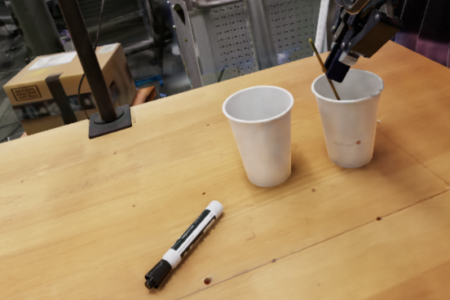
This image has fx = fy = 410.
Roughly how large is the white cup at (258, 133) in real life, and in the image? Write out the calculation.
True span ≈ 12.9 cm
Edge pixels: (258, 86), (258, 185)
Span in pixels = 185 − 86 = 99 px
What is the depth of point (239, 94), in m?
0.53
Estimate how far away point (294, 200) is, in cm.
50.0
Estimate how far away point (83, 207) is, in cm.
54.4
